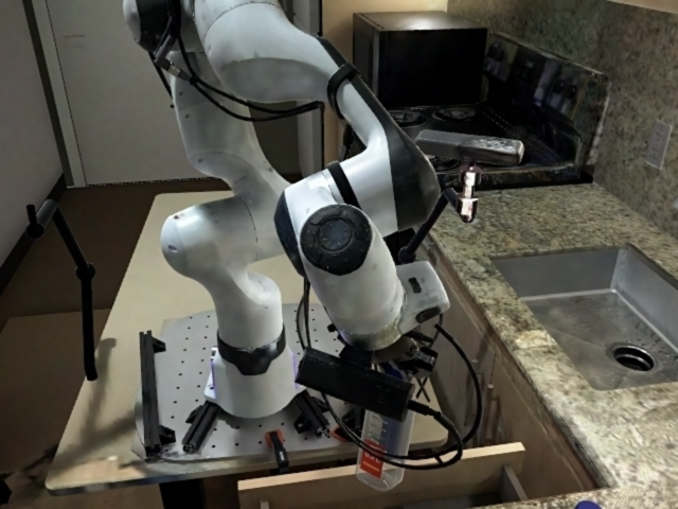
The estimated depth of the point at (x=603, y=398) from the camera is 1040 mm.
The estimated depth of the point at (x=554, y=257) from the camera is 1539 mm.
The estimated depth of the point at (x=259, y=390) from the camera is 1034 mm.
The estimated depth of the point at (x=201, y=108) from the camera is 879 mm.
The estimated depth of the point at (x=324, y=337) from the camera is 1307 mm.
